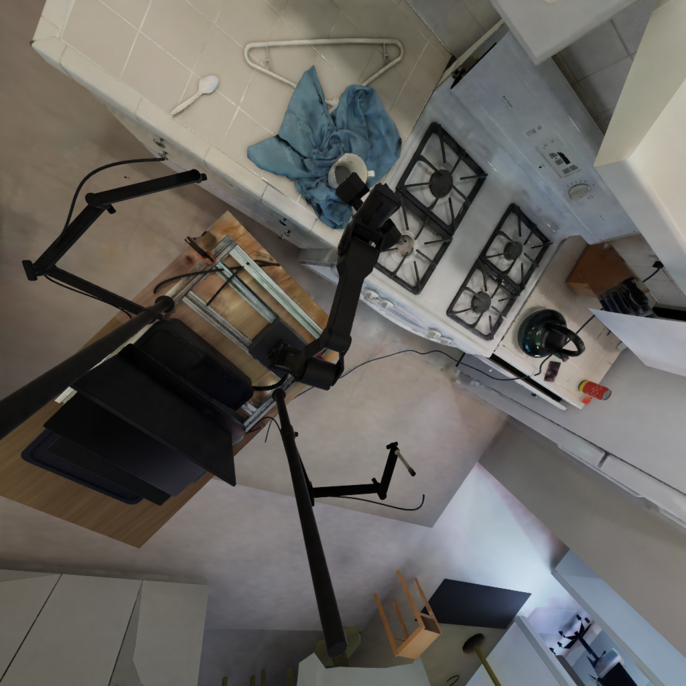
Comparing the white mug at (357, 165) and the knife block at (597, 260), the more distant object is the knife block.
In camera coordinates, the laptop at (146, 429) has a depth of 20.1 inches.
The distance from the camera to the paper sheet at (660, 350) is 41.1 inches.
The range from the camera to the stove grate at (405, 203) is 36.0 inches.
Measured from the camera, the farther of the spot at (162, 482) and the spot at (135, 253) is the spot at (135, 253).
